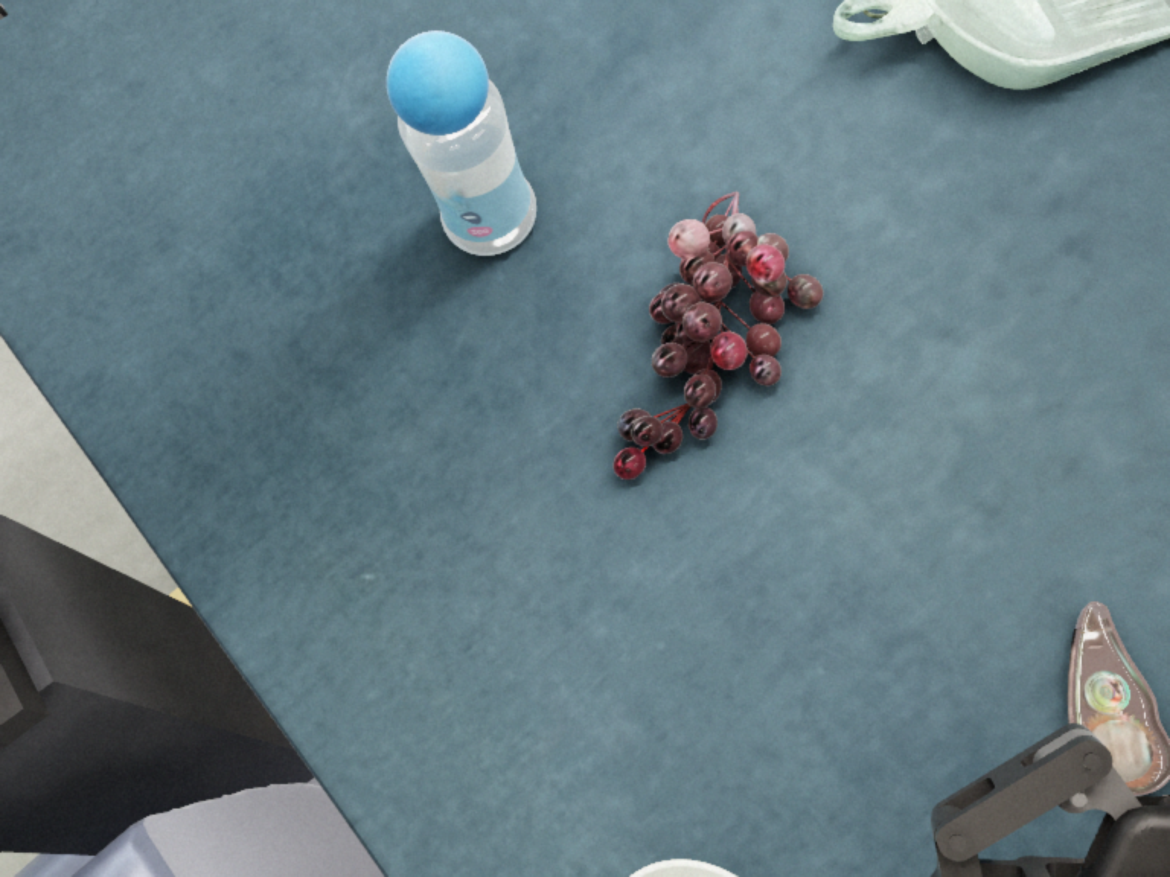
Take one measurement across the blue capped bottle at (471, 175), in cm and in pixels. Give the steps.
Real size ≈ 5.1 cm
Endpoints: (431, 191), (517, 158)
Size in the image = √((517 - 431)² + (191 - 158)²) = 92 px
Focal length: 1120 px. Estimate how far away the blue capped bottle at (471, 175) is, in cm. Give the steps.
Distance = focal length · real size / size in the image = 1120 · 5.1 / 92 = 62.1 cm
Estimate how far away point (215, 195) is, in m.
0.71
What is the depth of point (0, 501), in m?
1.52
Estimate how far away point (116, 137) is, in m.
0.74
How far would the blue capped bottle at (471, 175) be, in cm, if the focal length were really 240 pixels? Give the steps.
Distance = focal length · real size / size in the image = 240 · 5.1 / 92 = 13.3 cm
